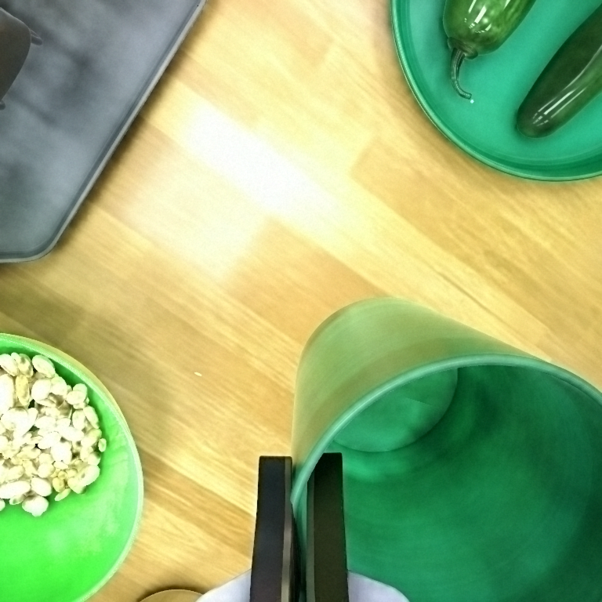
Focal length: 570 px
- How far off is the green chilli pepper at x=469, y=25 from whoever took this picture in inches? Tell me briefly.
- Close to 10.7 inches.
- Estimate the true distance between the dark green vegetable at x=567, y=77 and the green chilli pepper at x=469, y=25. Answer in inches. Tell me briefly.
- Estimated: 2.4 inches.
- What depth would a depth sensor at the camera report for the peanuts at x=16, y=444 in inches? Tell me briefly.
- 12.4 inches.
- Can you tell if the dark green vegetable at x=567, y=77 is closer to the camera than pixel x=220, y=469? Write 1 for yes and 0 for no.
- 1
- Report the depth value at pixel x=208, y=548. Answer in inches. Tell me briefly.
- Maybe 14.4 inches.
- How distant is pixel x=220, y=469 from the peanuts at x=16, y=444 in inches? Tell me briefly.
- Roughly 4.6 inches.
